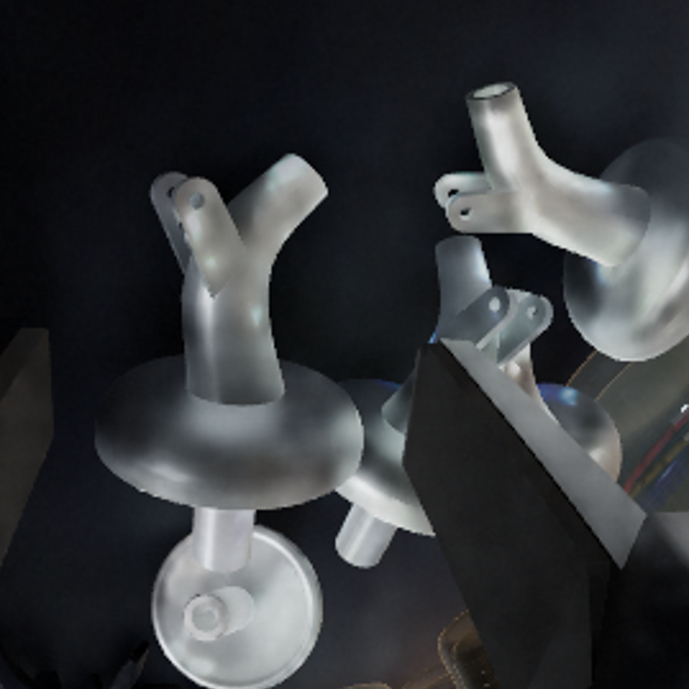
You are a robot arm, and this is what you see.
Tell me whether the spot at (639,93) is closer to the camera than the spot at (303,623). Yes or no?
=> yes
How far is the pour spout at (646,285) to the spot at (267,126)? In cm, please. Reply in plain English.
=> The real-world distance between the pour spout at (646,285) and the spot at (267,126) is approximately 5.2 centimetres.
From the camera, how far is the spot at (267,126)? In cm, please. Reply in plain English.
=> The spot at (267,126) lies at roughly 7.8 centimetres from the camera.
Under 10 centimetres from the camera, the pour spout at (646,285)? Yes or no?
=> yes
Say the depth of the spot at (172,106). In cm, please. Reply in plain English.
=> The spot at (172,106) lies at roughly 7.2 centimetres from the camera.
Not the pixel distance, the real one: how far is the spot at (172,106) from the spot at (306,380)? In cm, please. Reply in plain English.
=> Between the spot at (172,106) and the spot at (306,380), the distance is 3.9 centimetres.
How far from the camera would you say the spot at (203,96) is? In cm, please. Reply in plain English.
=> The camera sees the spot at (203,96) at a depth of 7.2 centimetres.
